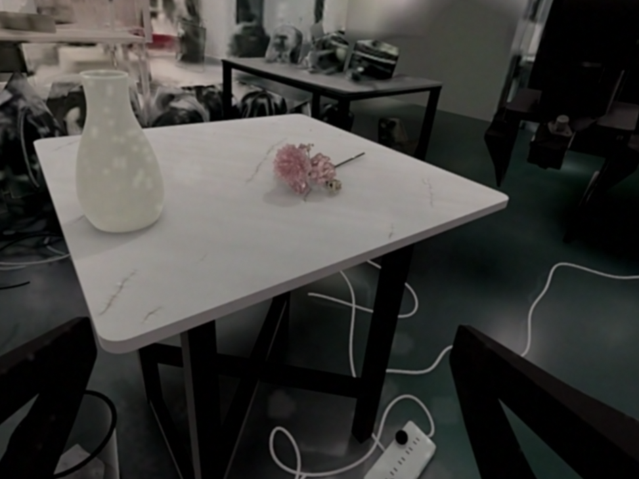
Input: The spot at (572, 51) relative to the end effector axis, up/down, as seen from the wrist camera?
Output: 0.050m up.
Input: The spot at (590, 2) relative to the end effector axis, up/down, as seen from the wrist camera?
Output: 0.087m up.
Input: What is the depth gap between the gripper fingertips and the spot at (638, 144), along the approach direction only?
Output: 0.251m.
Input: gripper pushed 0.64m where it points... still short of the spot at (590, 2)?
Output: No.
